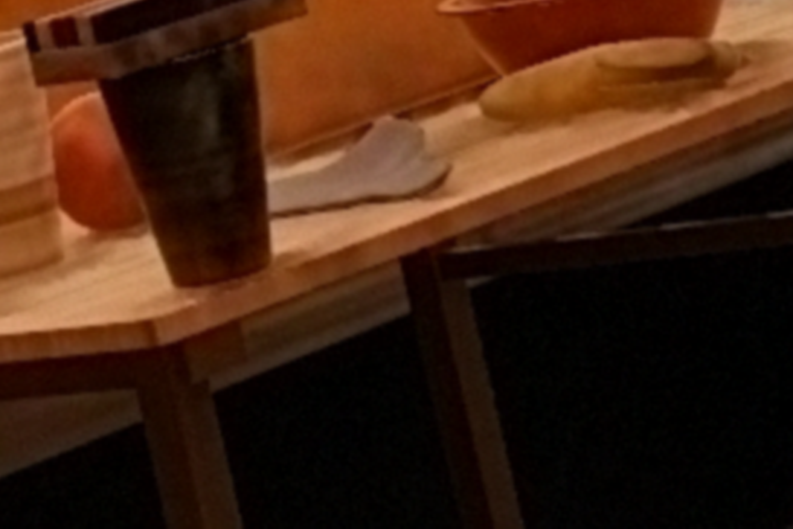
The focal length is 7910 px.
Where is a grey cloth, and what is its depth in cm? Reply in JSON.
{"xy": [376, 164], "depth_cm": 388.8}
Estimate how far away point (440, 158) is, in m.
3.930
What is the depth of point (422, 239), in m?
3.713
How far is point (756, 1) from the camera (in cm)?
429.5
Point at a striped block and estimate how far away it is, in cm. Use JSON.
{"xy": [187, 24], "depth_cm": 363.8}
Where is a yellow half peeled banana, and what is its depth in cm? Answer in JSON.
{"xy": [637, 82], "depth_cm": 394.6}
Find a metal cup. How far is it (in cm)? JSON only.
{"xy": [207, 135], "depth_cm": 363.0}
